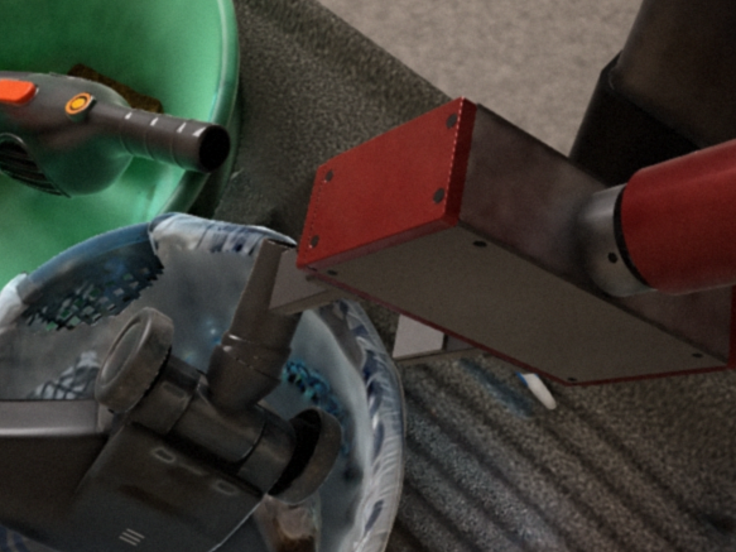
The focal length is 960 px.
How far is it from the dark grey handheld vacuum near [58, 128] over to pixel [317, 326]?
28.6 cm
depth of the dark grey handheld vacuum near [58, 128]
72.3 cm
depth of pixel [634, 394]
74.2 cm
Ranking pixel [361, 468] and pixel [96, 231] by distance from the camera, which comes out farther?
pixel [96, 231]
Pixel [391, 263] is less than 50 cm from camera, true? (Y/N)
Y
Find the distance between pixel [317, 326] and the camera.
58.3 cm
